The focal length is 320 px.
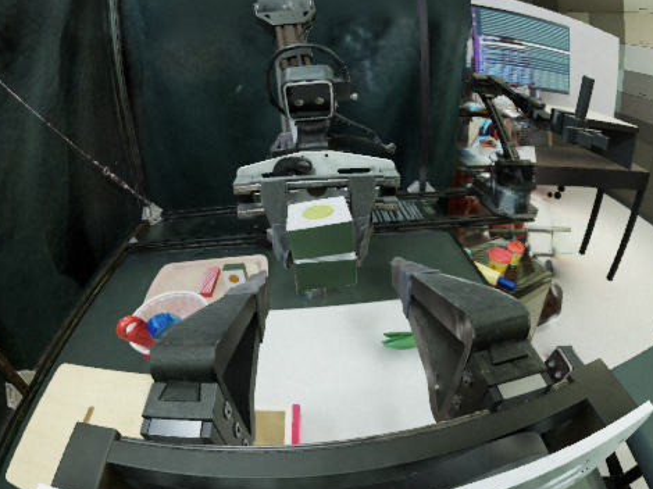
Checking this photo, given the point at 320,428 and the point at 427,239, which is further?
the point at 427,239

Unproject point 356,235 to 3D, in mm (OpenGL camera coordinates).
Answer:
(20, 6, -213)

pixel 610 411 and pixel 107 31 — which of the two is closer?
pixel 610 411

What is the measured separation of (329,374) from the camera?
1.205 feet

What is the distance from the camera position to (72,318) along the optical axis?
0.43m

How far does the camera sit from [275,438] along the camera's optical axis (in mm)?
265

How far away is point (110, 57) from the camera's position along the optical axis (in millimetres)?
560

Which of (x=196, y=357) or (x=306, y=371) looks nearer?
(x=196, y=357)

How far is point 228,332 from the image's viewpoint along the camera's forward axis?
0.288ft

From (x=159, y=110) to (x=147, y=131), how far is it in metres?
0.07

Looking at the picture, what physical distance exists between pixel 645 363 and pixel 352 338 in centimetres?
72.1

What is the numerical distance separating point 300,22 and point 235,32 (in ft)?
0.97

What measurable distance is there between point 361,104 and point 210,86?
0.37 metres

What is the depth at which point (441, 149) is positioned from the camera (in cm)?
80.4

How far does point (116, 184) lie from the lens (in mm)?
641

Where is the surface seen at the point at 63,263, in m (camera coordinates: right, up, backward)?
(-0.483, -0.037, -0.445)

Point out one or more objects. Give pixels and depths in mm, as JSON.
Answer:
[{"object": "green block", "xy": [338, 271], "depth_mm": 191}]

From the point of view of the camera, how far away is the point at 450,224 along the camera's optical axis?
2.211 feet
